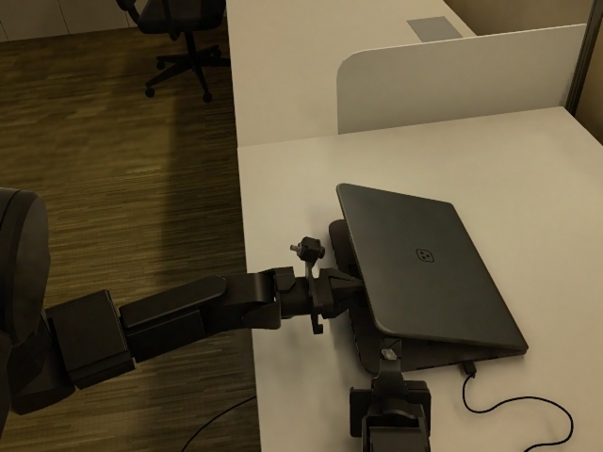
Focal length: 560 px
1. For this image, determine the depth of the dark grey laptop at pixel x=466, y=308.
Measured from the camera, the dark grey laptop at pixel x=466, y=308 is 84.2 centimeters away.
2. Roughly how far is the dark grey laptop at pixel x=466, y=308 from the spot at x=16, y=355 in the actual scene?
The distance of the dark grey laptop at pixel x=466, y=308 from the spot at x=16, y=355 is about 60.4 centimeters.
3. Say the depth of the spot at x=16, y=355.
In this image, the depth of the spot at x=16, y=355 is roughly 53.8 centimeters.
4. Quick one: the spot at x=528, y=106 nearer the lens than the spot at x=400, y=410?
no
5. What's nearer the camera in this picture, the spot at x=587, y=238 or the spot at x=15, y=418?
Out of the spot at x=587, y=238 and the spot at x=15, y=418, closest to the camera is the spot at x=587, y=238.
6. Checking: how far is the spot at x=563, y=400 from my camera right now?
The spot at x=563, y=400 appears at a camera distance of 77.3 centimeters.
